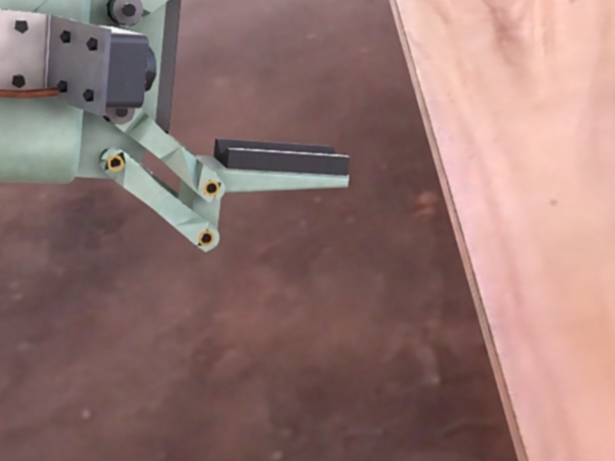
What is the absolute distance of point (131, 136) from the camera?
0.38 m

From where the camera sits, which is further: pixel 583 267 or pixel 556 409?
pixel 583 267

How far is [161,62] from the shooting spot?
0.38m

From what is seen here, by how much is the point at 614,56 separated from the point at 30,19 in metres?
0.31

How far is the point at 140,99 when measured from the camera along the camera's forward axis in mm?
342

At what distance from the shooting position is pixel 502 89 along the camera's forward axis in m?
0.53

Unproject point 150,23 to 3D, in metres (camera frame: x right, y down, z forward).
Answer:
(-0.055, -0.073, 0.372)

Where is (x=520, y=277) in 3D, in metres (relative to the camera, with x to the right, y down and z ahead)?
(0.090, 0.020, 0.446)

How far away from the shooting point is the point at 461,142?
0.51 m

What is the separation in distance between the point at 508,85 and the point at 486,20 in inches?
2.14

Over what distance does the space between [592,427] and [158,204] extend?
7.19 inches

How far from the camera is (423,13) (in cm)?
57.5

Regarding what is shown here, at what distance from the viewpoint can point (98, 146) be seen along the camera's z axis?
1.240ft

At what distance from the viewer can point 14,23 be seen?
34.5 centimetres

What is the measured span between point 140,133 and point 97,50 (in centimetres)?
5.3

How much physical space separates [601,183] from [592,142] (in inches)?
1.05

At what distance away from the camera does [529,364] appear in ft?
1.36

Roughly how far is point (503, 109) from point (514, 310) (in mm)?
124

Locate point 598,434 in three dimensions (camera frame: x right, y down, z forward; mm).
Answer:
(109, 76, 392)
